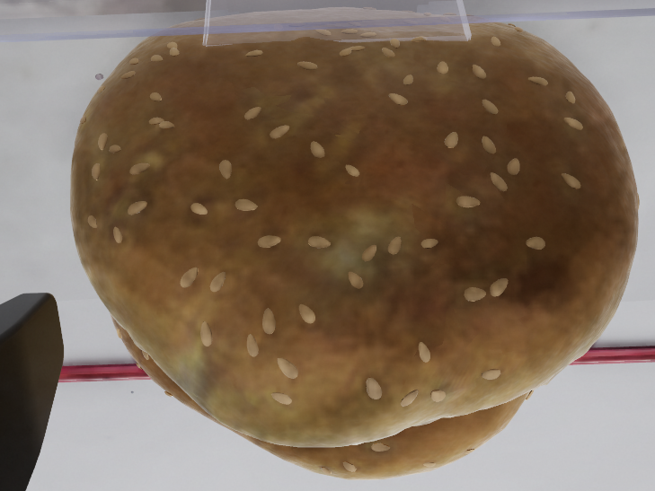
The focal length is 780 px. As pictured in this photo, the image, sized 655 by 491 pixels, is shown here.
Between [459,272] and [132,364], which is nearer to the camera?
[459,272]

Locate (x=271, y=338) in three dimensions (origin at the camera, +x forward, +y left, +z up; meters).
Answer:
(0.096, 0.007, -0.011)

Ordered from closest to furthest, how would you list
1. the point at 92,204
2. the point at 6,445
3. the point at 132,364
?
the point at 6,445 → the point at 92,204 → the point at 132,364

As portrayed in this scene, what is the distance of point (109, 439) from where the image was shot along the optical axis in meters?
0.328

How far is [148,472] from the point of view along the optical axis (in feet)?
1.182

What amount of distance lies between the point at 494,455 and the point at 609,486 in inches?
3.16

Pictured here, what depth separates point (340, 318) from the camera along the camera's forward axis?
0.094m

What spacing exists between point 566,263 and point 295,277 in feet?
0.119

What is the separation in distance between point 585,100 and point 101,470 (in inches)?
11.89

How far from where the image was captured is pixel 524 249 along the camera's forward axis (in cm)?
10.2

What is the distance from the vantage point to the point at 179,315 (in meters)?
0.101

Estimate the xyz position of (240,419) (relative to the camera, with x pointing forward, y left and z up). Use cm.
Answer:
(10.2, 1.1, -2.3)

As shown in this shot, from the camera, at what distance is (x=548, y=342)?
0.340 ft

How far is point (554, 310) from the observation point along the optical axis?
0.337 feet

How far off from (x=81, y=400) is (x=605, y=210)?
0.239 m

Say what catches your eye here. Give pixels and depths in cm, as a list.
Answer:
- sesame bun (368,225): 9.9 cm

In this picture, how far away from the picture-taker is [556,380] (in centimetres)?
30.1

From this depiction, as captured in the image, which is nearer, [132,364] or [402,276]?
[402,276]
